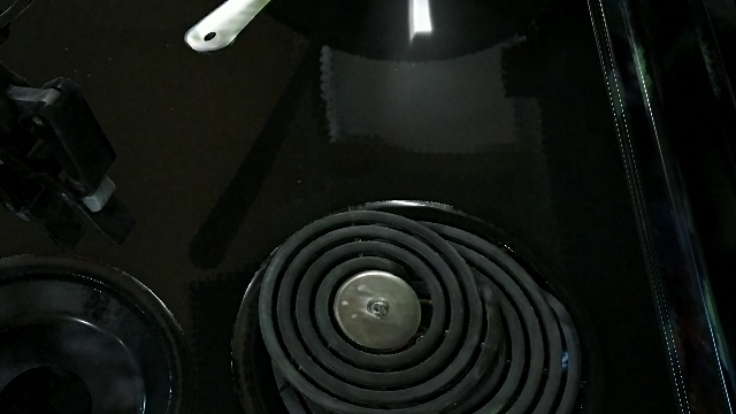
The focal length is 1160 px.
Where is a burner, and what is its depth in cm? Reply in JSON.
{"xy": [368, 298], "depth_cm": 71.0}
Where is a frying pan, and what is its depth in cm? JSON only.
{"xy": [207, 32], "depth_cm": 70.2}
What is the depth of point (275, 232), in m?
0.76
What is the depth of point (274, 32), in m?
0.86
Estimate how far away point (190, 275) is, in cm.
73.3
